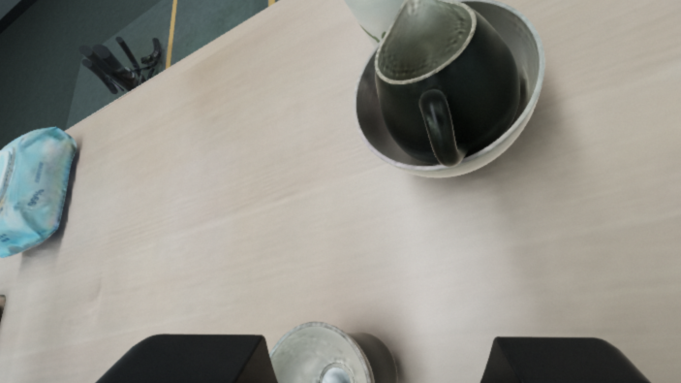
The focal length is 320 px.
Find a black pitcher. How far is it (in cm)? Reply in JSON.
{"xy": [461, 72], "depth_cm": 15.6}
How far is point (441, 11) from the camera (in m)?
0.19
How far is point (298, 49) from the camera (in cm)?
34.4
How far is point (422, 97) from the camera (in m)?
0.15
